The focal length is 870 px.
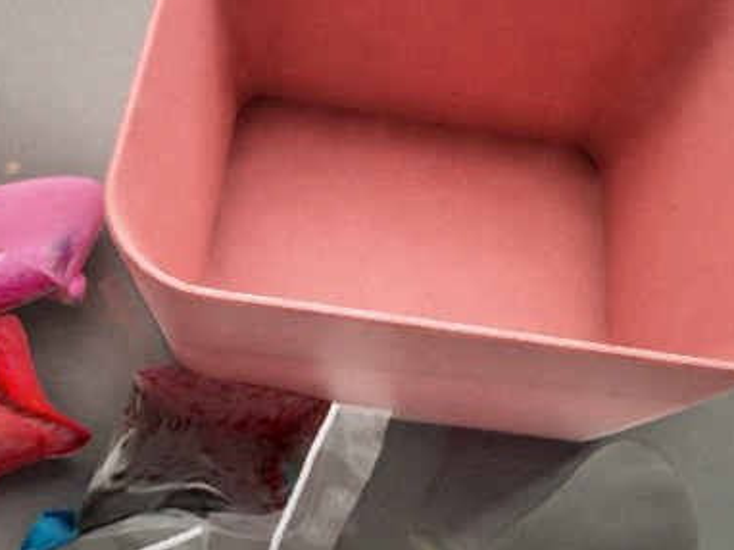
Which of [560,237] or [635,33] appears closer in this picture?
[635,33]

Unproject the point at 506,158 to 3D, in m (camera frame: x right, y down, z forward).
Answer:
(0.054, -0.045, 0.336)

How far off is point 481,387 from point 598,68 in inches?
5.39

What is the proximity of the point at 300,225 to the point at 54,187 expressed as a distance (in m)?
0.083

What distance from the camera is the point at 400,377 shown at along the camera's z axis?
0.229 meters

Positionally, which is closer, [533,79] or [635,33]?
[635,33]

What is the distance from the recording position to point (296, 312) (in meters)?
0.184

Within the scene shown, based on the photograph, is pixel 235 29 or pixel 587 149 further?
pixel 587 149

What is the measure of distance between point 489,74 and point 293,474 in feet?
0.508

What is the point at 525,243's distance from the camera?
0.321 metres

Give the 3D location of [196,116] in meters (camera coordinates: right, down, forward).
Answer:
(-0.051, -0.048, 0.261)

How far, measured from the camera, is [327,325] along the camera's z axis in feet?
0.624

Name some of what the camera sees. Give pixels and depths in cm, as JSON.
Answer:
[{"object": "pink box", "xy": [635, 120], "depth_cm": 31.2}]

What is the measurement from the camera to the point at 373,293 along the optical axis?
30.5cm

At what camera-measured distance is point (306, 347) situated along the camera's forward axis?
0.688 ft

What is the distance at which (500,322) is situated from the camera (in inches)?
12.08

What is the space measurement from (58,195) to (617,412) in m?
0.183

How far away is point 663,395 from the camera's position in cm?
21.6
